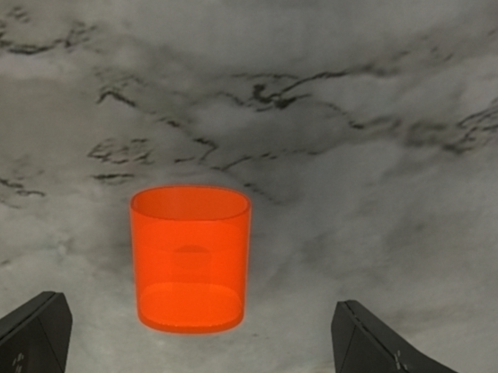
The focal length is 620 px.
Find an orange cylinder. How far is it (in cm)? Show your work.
Pixel: (200, 261)
Edge pixels: (190, 185), (190, 334)
Apparent span = 334 - 185 = 149 px
Physical span ≈ 3.5 cm
Depth = focal length · physical span / apparent span = 620 · 3.5 / 149 = 14.6 cm
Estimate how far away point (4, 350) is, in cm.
10.3
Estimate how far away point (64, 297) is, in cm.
13.9
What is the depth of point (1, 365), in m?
0.101
